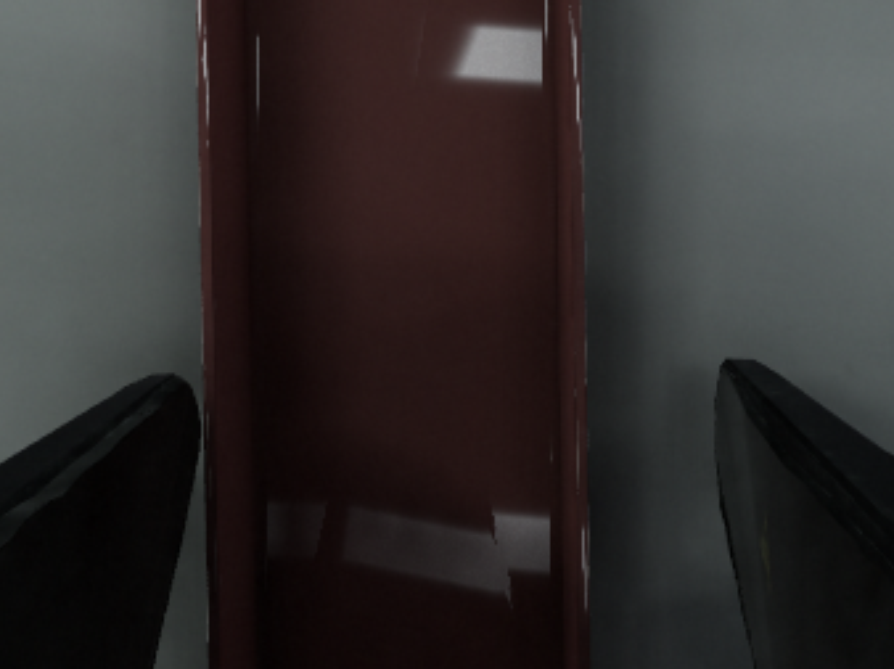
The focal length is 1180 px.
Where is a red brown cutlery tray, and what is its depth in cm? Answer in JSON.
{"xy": [392, 390], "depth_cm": 16.3}
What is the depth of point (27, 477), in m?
0.106
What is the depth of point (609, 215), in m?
0.165
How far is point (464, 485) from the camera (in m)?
0.163
